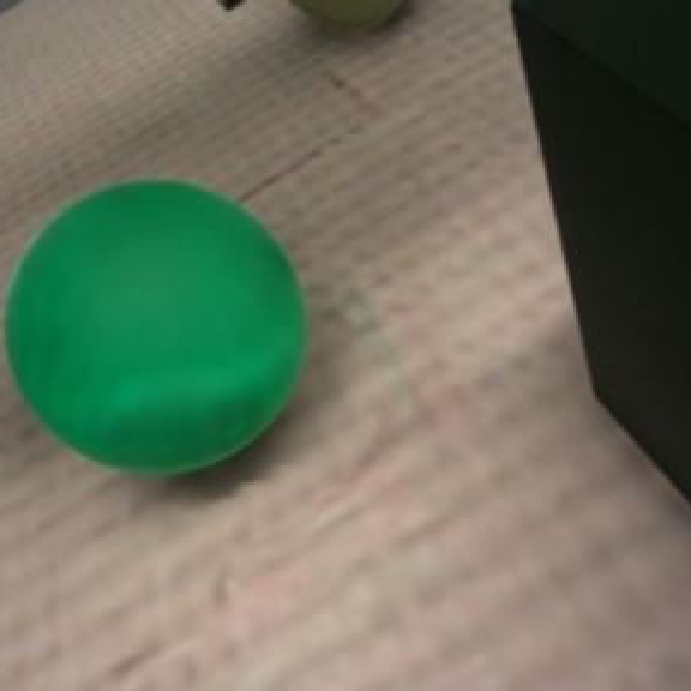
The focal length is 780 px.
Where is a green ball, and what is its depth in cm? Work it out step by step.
Location: (118, 310)
Edge pixels: (4, 327), (306, 327)
Size in pixels = 306 − 4 = 302 px
Physical size ≈ 5.7 cm
Depth = focal length × physical size ÷ size in pixels = 780 × 5.7 ÷ 302 = 14.7 cm
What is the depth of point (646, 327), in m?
0.111
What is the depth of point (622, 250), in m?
0.104
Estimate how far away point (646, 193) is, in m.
0.088
